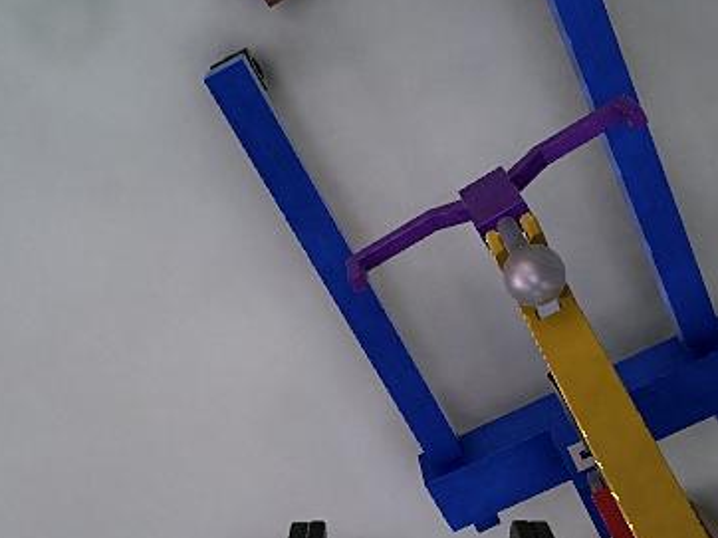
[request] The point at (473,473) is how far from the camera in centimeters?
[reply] 38.0 centimetres
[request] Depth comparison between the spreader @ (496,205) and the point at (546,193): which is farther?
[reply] the point at (546,193)
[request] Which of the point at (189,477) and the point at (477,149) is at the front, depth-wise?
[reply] the point at (477,149)
